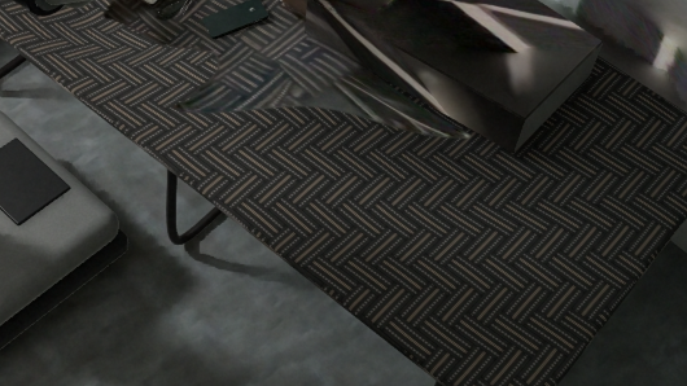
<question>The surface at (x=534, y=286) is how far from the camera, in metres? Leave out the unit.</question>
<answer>2.20</answer>
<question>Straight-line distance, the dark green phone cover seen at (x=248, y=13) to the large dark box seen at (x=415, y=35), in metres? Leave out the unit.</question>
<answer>0.43</answer>
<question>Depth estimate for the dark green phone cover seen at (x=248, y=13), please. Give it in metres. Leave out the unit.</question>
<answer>2.58</answer>
